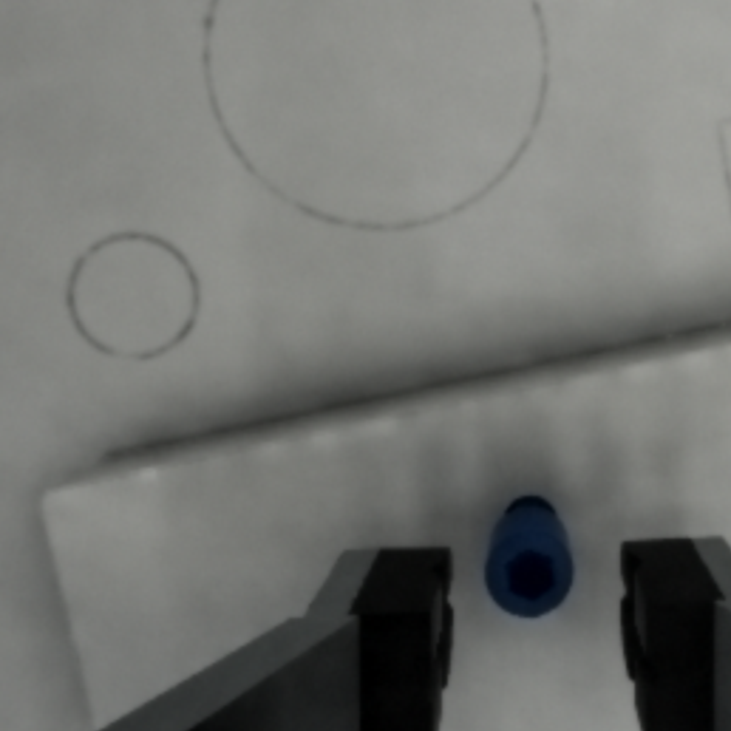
**Question:** Looking at this photo, what's the depth of the small blue fastener at (536,545)?
**Answer:** Close to 80 millimeters.

**Question:** Work out which of pixel (471,239) and pixel (366,613) is closer to the camera.
**Answer:** Pixel (366,613) is in front.

**Question:** Which of these is closer to the viewer: pixel (335,335) or pixel (712,256)?
**Answer:** Pixel (712,256) sits closer.

